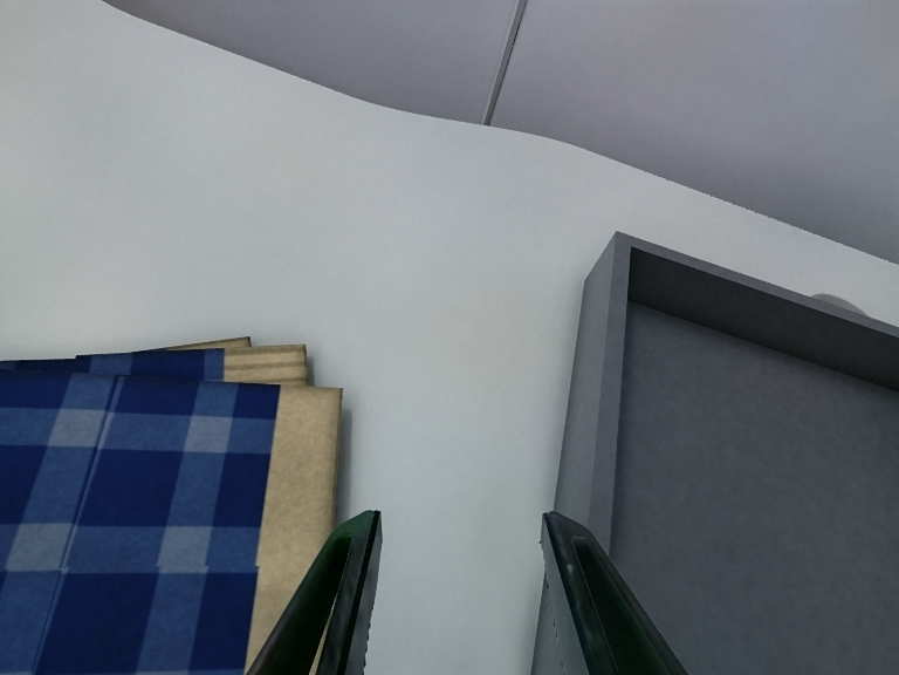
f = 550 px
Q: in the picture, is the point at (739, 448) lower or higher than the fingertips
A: The point at (739, 448) is higher in the picture.
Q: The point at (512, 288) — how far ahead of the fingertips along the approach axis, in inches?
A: Something like 7.1 in.
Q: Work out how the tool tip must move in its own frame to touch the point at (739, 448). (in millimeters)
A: You'd move 132 mm right, 59 mm down and 123 mm forward.
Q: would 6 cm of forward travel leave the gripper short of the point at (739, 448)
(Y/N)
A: Y
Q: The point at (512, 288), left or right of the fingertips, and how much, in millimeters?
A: It comes to 30 mm right.
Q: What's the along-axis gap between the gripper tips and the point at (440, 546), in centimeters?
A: The point at (440, 546): 6.8 cm.
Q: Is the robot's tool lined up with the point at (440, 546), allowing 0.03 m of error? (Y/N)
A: N
